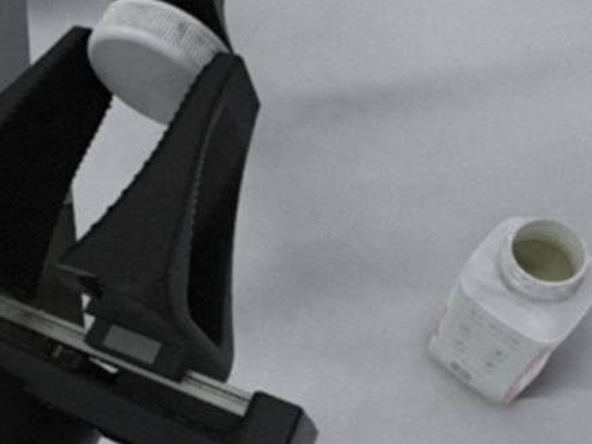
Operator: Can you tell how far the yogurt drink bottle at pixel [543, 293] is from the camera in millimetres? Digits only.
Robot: 342
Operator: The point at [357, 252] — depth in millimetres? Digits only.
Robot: 482
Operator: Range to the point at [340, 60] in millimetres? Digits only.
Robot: 567
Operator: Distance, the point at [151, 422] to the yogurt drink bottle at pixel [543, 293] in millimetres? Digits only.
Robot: 253
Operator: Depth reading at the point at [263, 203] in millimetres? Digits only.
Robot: 502
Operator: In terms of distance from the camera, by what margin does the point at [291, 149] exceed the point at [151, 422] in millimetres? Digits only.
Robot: 394
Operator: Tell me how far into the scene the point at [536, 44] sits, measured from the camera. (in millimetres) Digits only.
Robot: 572
